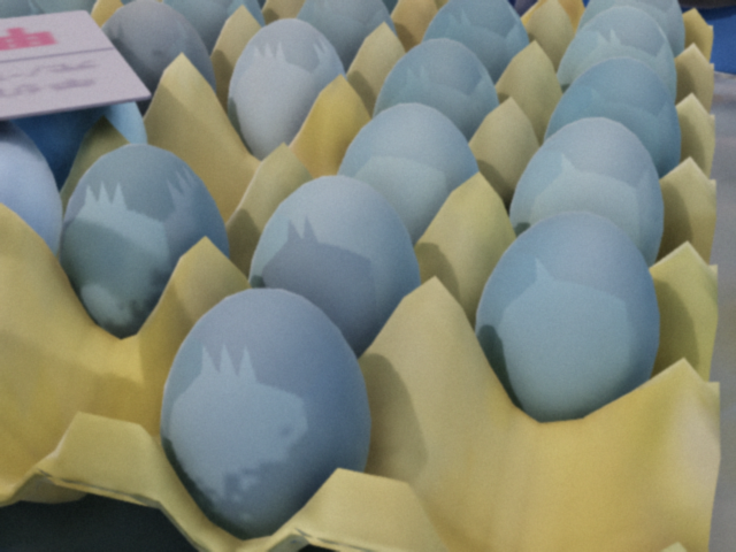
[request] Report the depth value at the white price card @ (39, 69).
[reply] 10.8 inches
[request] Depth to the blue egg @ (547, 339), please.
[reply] 8.5 inches
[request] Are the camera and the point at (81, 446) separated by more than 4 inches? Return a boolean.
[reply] true
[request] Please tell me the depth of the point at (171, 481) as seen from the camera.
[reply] 7.5 inches
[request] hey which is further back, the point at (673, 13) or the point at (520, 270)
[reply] the point at (673, 13)
